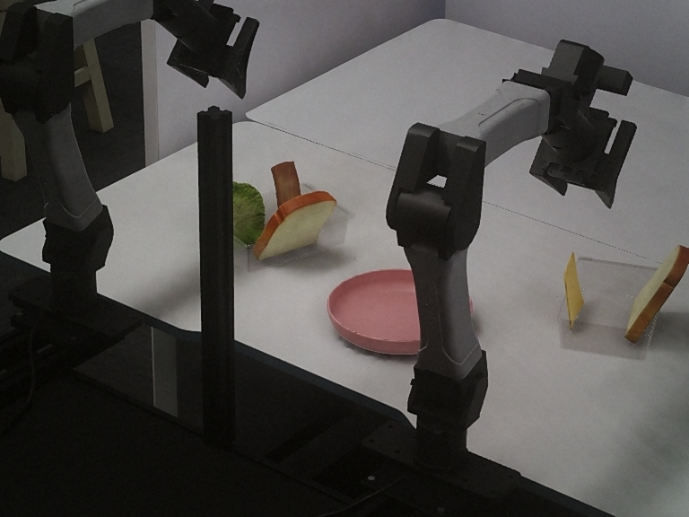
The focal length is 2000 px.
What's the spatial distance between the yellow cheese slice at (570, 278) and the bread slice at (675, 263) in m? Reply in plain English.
approx 0.16 meters
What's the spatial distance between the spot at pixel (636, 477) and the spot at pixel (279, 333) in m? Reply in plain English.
approx 0.57 meters
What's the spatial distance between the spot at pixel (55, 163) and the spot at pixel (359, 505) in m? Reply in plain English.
approx 0.61 meters
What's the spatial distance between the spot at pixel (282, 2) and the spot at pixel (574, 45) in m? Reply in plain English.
approx 1.09 meters
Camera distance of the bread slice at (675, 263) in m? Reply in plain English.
About 2.76 meters from the camera.
